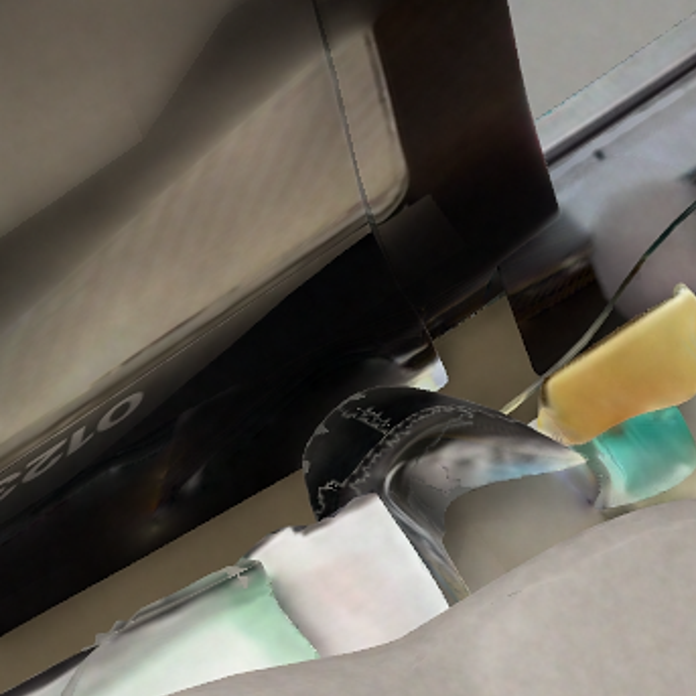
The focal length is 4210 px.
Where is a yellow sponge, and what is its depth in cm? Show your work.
Location: (668, 343)
Edges: (600, 340), (651, 411)
Apparent span = sqrt((651 - 600)**2 + (411 - 340)**2) = 87 px
Physical span ~ 3.1 cm
Depth = focal length * physical span / apparent span = 4210 * 3.1 / 87 = 150.0 cm
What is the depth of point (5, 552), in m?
1.482
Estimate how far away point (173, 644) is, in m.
1.381
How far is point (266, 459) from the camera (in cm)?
151.9
